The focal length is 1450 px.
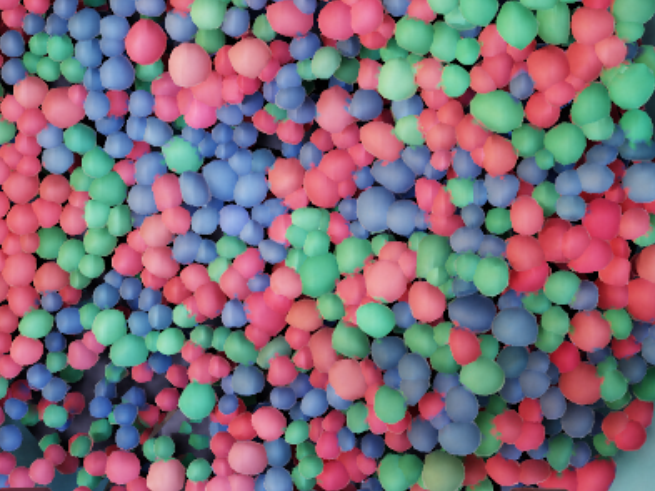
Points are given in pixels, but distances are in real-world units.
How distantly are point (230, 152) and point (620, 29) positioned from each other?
7.1 cm

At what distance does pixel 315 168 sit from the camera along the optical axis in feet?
0.86

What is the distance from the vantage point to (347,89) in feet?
0.85

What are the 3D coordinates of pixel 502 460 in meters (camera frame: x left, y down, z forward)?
(-0.031, 0.038, 0.258)

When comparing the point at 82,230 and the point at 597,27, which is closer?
the point at 597,27

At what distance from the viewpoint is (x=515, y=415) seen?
0.840 feet

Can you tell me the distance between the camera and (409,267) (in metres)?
0.26

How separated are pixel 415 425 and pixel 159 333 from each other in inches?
1.98

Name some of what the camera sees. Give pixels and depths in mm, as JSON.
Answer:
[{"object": "colorful beads", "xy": [227, 200], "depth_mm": 266}]

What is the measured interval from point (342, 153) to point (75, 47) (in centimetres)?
5.1

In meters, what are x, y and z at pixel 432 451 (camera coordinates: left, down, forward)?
(-0.018, 0.036, 0.258)

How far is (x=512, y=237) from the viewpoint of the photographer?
0.25 meters

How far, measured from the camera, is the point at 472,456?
0.26 m

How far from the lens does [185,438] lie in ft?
0.90

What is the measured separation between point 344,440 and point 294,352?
0.065 ft

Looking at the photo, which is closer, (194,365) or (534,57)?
(534,57)

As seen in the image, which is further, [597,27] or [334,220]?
[334,220]

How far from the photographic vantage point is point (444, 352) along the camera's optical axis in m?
0.25
